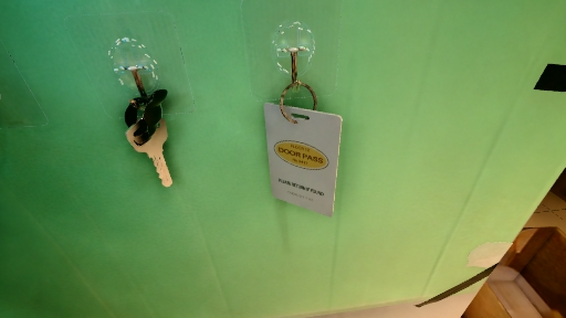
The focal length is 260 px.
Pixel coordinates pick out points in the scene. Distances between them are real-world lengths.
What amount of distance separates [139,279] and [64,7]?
9.72 inches

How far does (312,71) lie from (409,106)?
0.256 ft

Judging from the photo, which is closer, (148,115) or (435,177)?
(148,115)

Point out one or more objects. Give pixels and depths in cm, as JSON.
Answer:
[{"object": "white card", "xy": [297, 165], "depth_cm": 18.5}, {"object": "silver key", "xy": [152, 144], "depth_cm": 17.0}]

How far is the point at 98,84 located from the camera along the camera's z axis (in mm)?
156

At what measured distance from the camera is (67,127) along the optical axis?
0.554 feet

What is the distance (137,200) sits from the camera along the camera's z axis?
8.21 inches

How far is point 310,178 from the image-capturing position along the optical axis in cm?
18.6

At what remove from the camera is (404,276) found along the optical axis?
314 millimetres

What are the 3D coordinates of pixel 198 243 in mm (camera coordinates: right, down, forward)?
(-81, 81, 244)

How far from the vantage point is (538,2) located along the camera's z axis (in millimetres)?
155

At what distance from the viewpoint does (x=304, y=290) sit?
309mm

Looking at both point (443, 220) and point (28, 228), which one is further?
point (443, 220)

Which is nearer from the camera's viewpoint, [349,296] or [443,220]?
[443,220]

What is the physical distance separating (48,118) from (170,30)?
101 millimetres

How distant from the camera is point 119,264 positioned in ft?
0.82

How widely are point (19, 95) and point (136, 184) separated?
0.284 feet

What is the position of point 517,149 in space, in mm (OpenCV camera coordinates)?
(200, -8, 218)
